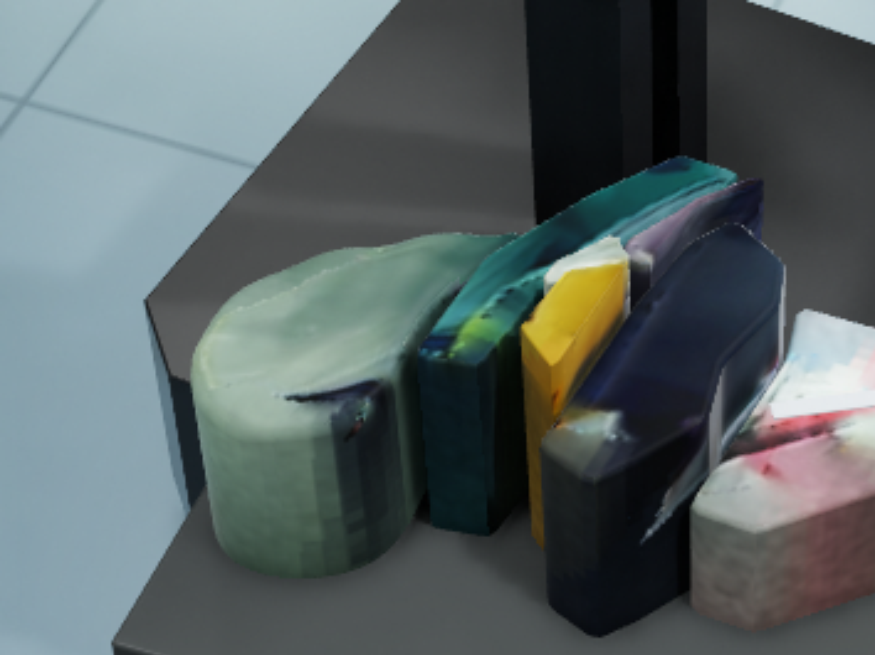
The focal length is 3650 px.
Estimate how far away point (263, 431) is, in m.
2.31
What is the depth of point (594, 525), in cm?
230.4
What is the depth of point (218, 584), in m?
2.40
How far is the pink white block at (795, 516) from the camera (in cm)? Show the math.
Physical size ≈ 21.6 cm
Edges: (760, 630), (856, 323)
Size in pixels = √((856 - 760)² + (630 - 323)²) = 322 px
Distance = focal length × physical size / size in pixels = 3650 × 21.6 / 322 = 244.8 cm
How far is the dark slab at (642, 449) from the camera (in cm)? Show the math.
Physical size ≈ 28.7 cm
Edges: (571, 622), (737, 222)
Size in pixels = √((737 - 571)² + (622 - 222)²) = 433 px
Distance = focal length × physical size / size in pixels = 3650 × 28.7 / 433 = 241.9 cm
